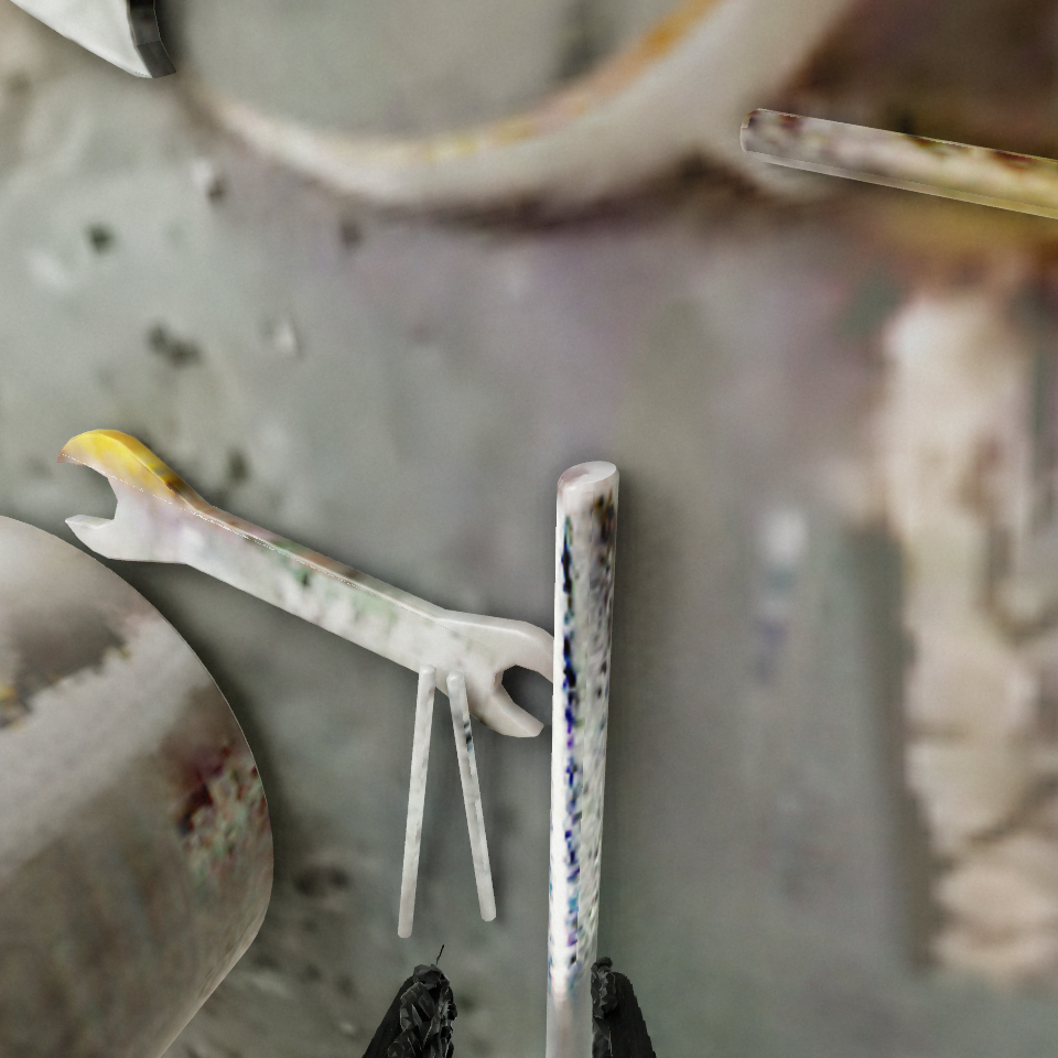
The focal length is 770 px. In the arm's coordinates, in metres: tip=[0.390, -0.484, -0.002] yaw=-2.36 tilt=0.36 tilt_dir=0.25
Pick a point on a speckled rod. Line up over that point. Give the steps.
Speckled rod: pixel (587, 611)
Going straight down, the gripper lands at: (548, 929)
Gap right in the image ≈ 0.007 m
Gap up in the image ≈ 0.054 m
Image right, in the arm's axes = (cos(yaw), sin(yaw)) = (cos(-2.36), sin(-2.36)) = (-0.710, -0.704)
Image up, in the arm's axes = (-sin(yaw), cos(yaw)) = (0.704, -0.710)
Move = gap right × image right + gap up × image up = 0.007 × (-0.710, -0.704) + 0.054 × (0.704, -0.710) = (0.033, -0.043) m
New position = tip + move = (0.390, -0.484) + (0.033, -0.043) = (0.423, -0.527) m
Distance to move = √(0.033² + (-0.043)²) = 0.054 m
Lined up before moving (within 0.02 m)? 0.054 ≥ 0.02, so no
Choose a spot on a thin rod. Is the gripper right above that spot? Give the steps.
Thin rod: pixel (477, 845)
Going straight down, the gripper lands at: (548, 929)
Gap right in the image ≈ -0.014 m
Gap up in the image ≈ 0.006 m
Image right, in the arm's axes = (cos(yaw), sin(yaw)) = (cos(-2.36), sin(-2.36)) = (-0.710, -0.704)
Image up, in the arm's axes = (-sin(yaw), cos(yaw)) = (0.704, -0.710)
Move = gap right × image right + gap up × image up = -0.014 × (-0.710, -0.704) + 0.006 × (0.704, -0.710) = (0.014, 0.006) m
New position = tip + move = (0.390, -0.484) + (0.014, 0.006) = (0.404, -0.478) m
Distance to move = √(0.014² + 0.006²) = 0.015 m
Lined up (within 0.02 m)? 0.015 < 0.02, so yes
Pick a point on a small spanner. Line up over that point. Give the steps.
Small spanner: pixel (205, 532)
Going straight down, the gripper lands at: (548, 929)
Gap right in the image ≈ -0.058 m
Gap up in the image ≈ 0.055 m
Image right, in the arm's axes = (cos(yaw), sin(yaw)) = (cos(-2.36), sin(-2.36)) = (-0.710, -0.704)
Image up, in the arm's axes = (-sin(yaw), cos(yaw)) = (0.704, -0.710)
Move = gap right × image right + gap up × image up = -0.058 × (-0.710, -0.704) + 0.055 × (0.704, -0.710) = (0.080, 0.002) m
New position = tip + move = (0.390, -0.484) + (0.080, 0.002) = (0.470, -0.482) m
Distance to move = √(0.080² + 0.002²) = 0.080 m
Lined up before moving (within 0.02 m)? 0.080 ≥ 0.02, so no
